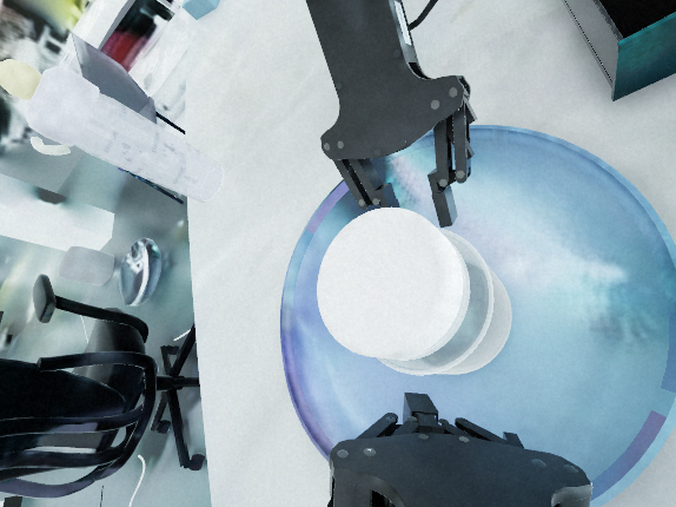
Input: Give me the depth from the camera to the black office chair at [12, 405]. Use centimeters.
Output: About 89.8 cm
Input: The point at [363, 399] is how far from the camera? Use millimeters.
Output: About 242 mm
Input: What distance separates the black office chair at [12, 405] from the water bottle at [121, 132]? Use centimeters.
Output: About 101.4 cm
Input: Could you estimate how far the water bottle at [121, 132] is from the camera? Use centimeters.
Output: About 37.1 cm
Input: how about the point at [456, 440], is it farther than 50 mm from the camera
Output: Yes
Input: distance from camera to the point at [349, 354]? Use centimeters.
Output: About 26.3 cm
